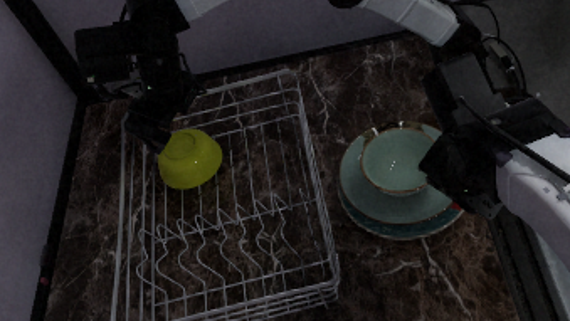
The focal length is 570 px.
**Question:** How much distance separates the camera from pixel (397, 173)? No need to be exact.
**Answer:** 35 in

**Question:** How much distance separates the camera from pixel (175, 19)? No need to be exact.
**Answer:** 28 in

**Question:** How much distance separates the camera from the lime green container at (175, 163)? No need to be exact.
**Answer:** 38 in

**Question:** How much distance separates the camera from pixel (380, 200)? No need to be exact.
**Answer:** 35 in

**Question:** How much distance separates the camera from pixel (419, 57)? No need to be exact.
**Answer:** 42 in

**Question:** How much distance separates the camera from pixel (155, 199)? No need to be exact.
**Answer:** 40 in

